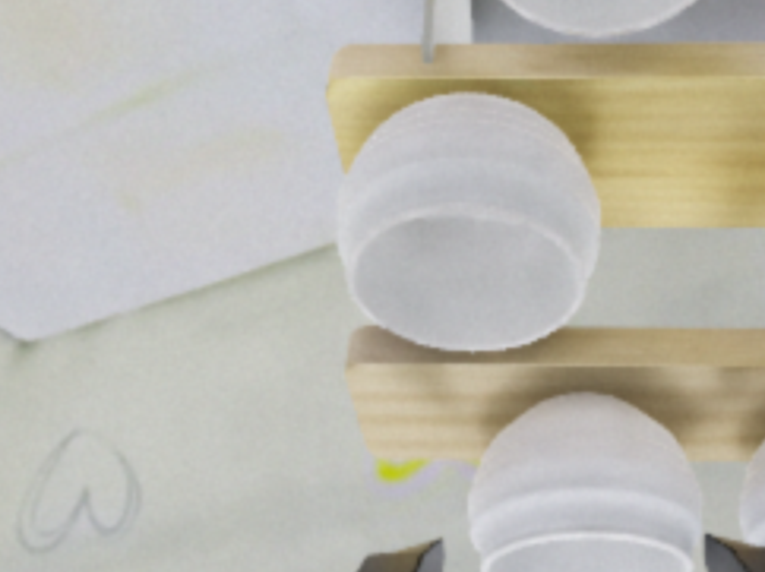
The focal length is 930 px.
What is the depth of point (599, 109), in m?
0.221
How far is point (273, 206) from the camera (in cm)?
45.8
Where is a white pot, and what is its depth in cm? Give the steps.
Position in the image: (599, 507)
Edge pixels: (468, 499), (701, 499)
Apparent size = 701 − 468 = 233 px
Actual size ≈ 5.8 cm
Distance = focal length × actual size / apparent size = 930 × 5.8 / 233 = 23.2 cm
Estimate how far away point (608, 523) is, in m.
0.214
